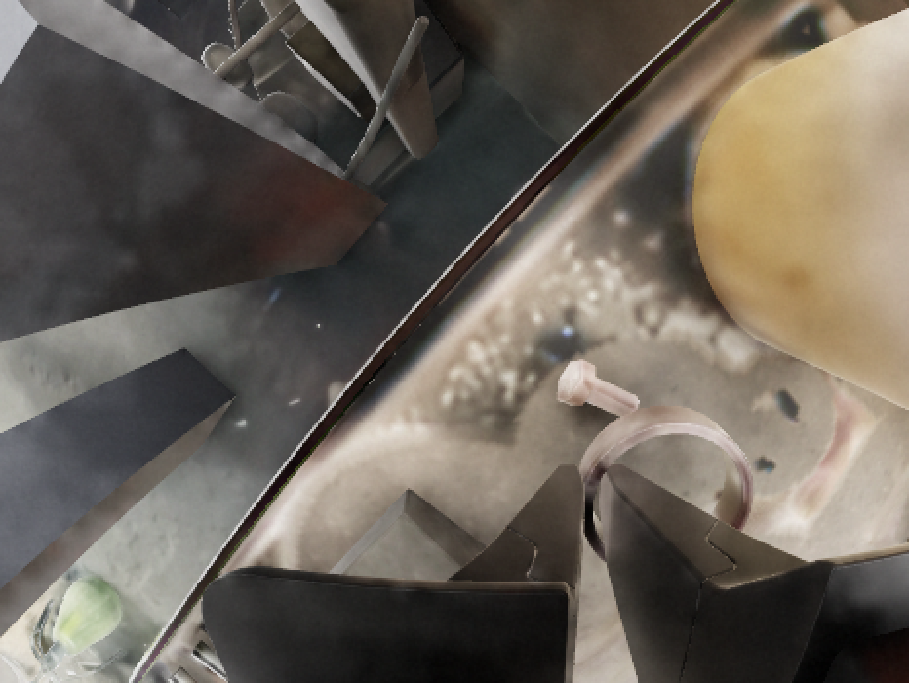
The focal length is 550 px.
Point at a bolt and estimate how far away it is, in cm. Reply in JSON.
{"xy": [621, 401], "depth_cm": 12.3}
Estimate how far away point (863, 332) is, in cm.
7.2
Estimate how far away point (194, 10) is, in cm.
76.2
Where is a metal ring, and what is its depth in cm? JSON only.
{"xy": [607, 440], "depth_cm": 10.2}
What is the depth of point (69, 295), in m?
0.204
